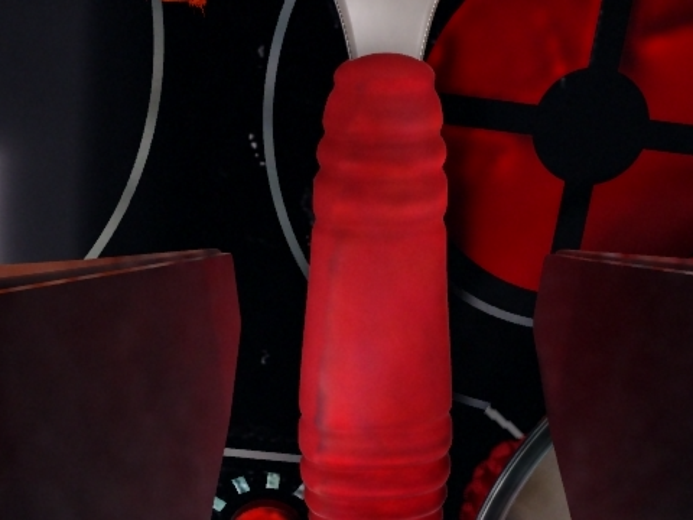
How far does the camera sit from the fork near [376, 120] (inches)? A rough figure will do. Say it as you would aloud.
Five inches.

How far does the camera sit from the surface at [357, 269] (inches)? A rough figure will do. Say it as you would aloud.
Five inches.

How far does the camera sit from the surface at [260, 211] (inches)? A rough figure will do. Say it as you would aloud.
Six inches.

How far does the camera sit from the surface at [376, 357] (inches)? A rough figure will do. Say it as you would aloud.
Five inches.

